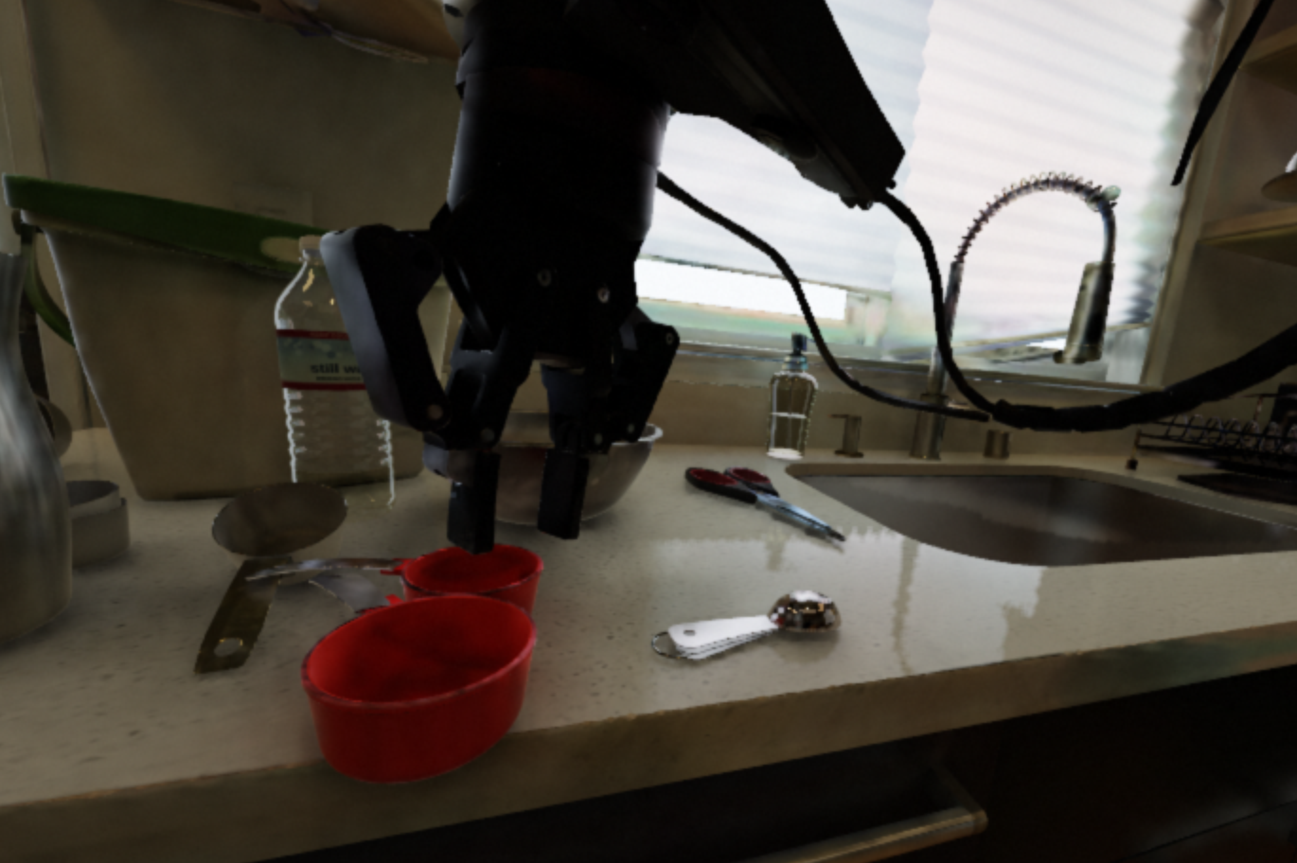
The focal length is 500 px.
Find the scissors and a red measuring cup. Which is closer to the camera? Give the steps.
Scissors: at (726, 481), depth ≈ 57.2 cm
Red measuring cup: at (379, 670), depth ≈ 20.2 cm
Comparison: 20.2 < 57.2
Answer: red measuring cup
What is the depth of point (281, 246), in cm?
37.2
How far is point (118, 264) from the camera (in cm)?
33.8
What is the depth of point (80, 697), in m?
0.187
